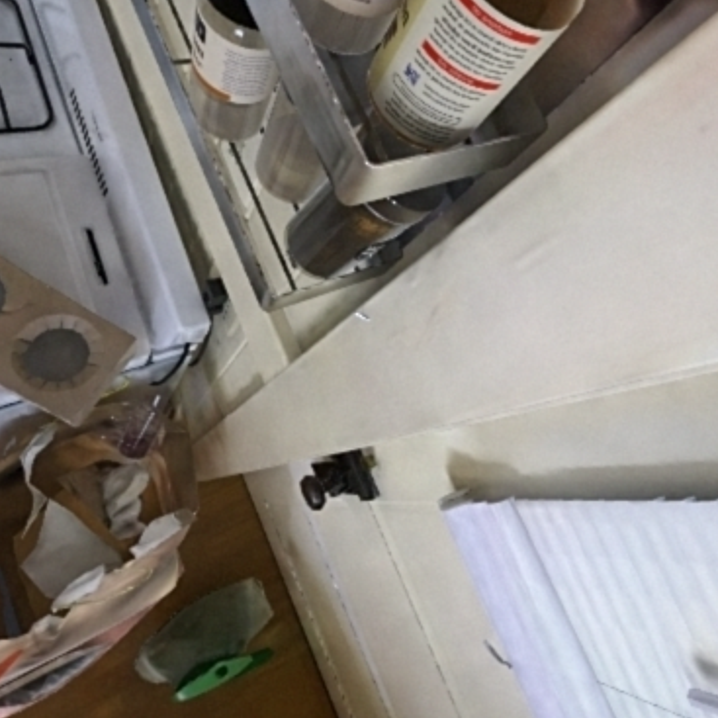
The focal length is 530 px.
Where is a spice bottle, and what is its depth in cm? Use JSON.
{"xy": [460, 6], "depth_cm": 14.4}
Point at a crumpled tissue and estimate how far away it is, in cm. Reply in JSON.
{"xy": [124, 486], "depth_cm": 78.4}
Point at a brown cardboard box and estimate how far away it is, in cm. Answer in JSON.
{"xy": [42, 368], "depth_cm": 61.4}
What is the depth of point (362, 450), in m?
0.754
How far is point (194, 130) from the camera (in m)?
0.289
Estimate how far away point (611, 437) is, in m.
0.373
